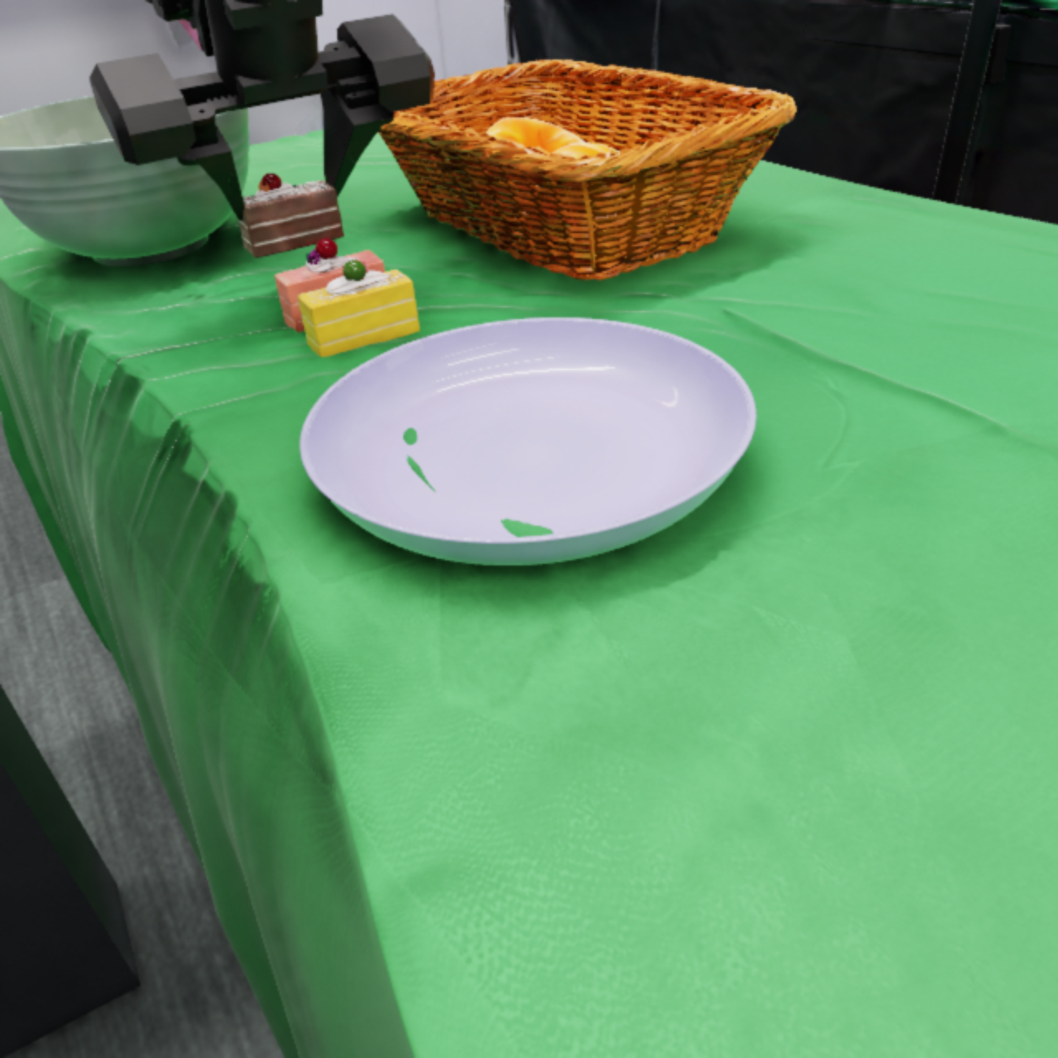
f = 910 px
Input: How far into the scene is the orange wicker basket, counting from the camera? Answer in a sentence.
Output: It's roughly 55.2 centimetres from the lens.
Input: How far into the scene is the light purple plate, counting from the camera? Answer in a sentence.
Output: It's roughly 45.5 centimetres from the lens.
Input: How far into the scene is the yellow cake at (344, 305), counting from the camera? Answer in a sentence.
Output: It's roughly 51.3 centimetres from the lens.
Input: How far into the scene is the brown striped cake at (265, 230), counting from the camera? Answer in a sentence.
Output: It's roughly 58.6 centimetres from the lens.
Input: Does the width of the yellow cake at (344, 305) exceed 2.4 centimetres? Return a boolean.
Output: true
